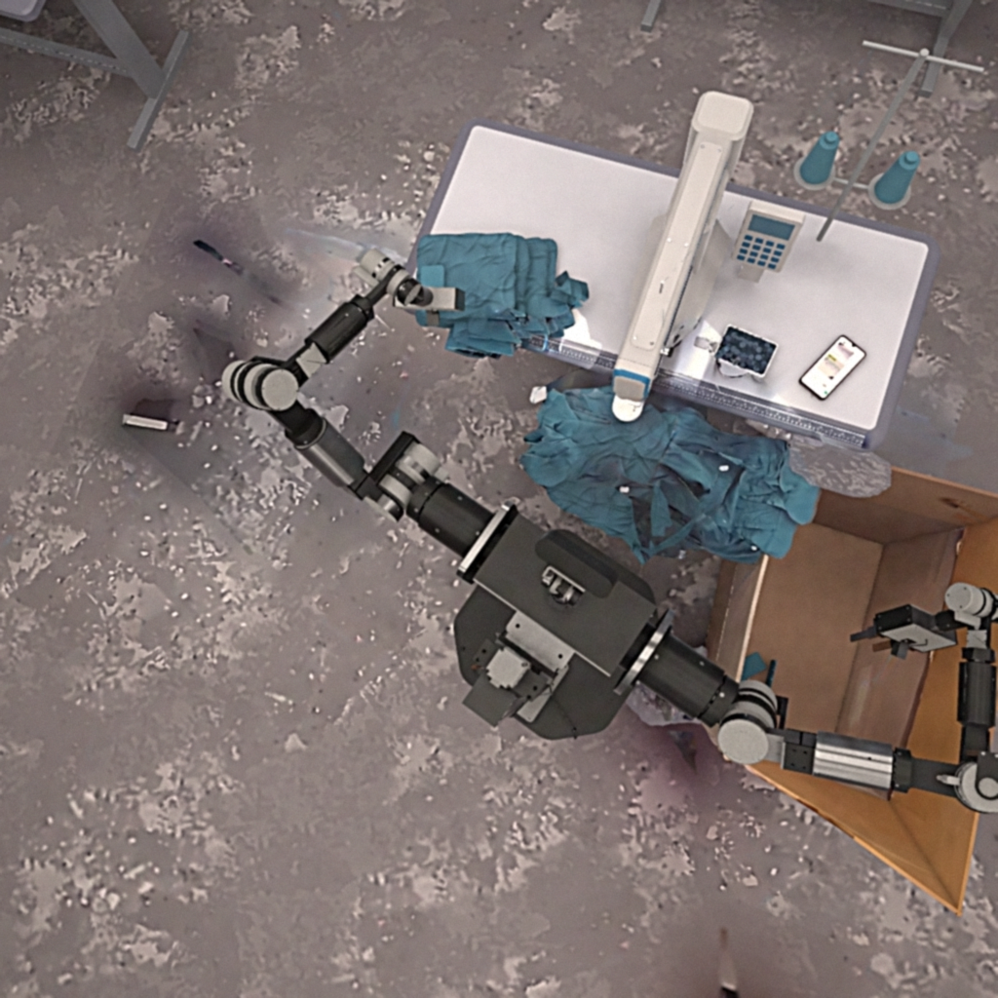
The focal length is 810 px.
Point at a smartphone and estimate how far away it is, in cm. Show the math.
Location: (830, 371)
Edges: (809, 392), (855, 343)
Size in pixels = sqrt((855 - 809)**2 + (392 - 343)**2) = 67 px
Real size ~ 16.4 cm
Distance = focal length * real size / size in pixels = 810 * 16.4 / 67 = 198.3 cm
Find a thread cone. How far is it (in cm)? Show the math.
Location: (822, 166)
Edges: (807, 182), (838, 136)
Size in pixels = sqrt((838 - 807)**2 + (182 - 136)**2) = 55 px
Real size ~ 12.1 cm
Distance = focal length * real size / size in pixels = 810 * 12.1 / 55 = 178.2 cm
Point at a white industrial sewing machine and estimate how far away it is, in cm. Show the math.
Location: (700, 187)
Edges: (620, 419), (741, 97)
Size in pixels = sqrt((741 - 620)**2 + (419 - 97)**2) = 344 px
Real size ~ 69.5 cm
Distance = focal length * real size / size in pixels = 810 * 69.5 / 344 = 163.6 cm
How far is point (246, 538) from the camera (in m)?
2.772
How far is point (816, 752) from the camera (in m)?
1.483
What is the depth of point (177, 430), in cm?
287.3
